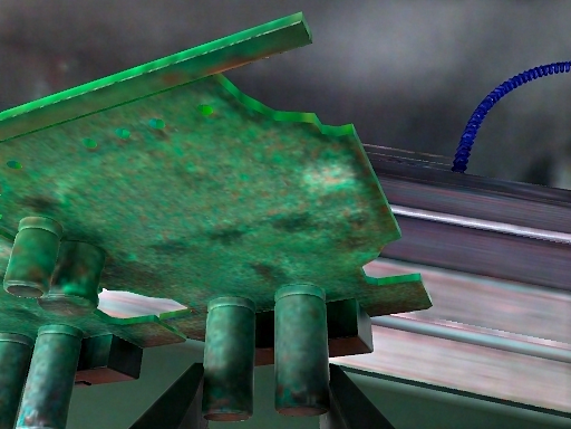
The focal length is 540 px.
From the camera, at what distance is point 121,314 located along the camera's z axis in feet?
0.590

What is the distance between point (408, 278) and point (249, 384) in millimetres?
37

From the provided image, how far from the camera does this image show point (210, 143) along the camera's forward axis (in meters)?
0.068

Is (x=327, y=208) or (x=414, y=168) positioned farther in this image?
(x=414, y=168)

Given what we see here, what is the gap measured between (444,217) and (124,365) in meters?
0.112

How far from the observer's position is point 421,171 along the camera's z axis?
24.2cm

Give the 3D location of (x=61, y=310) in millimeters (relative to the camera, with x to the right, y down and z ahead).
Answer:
(-37, 16, 90)

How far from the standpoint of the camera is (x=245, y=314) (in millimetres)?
109

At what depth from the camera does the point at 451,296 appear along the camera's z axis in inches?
6.03

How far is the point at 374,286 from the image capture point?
4.22 inches

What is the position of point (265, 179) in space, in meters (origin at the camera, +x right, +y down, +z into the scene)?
(-0.003, -0.005, 0.075)

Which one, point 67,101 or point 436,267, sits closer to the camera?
point 67,101

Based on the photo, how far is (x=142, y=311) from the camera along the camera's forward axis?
0.177 m

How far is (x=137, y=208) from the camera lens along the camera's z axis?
82 millimetres

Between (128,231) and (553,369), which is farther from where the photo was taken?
(553,369)

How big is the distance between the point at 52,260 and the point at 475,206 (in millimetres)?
149

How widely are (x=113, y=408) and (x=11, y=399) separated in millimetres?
84
